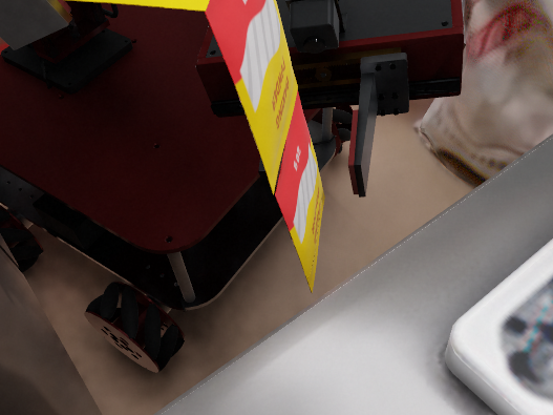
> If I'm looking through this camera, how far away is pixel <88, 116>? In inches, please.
37.6 in.
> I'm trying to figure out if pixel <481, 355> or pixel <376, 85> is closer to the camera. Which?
Pixel <481, 355>.
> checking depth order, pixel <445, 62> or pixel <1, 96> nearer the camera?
Pixel <445, 62>.
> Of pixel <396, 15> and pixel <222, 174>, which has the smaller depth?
Pixel <396, 15>.
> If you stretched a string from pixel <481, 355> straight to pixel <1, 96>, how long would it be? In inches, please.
40.7 in.
